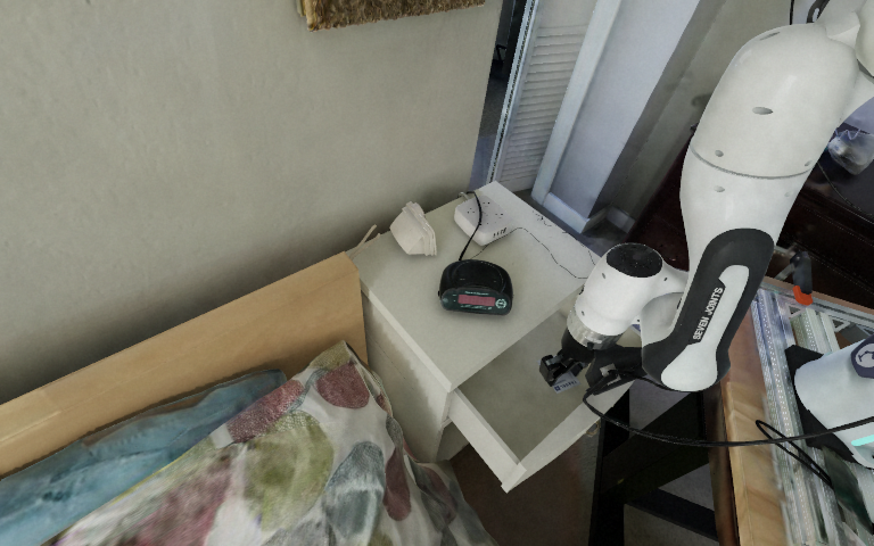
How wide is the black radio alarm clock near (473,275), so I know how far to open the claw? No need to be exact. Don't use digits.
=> Fourteen centimetres.
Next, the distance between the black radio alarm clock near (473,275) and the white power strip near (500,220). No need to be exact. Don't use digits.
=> Nineteen centimetres.
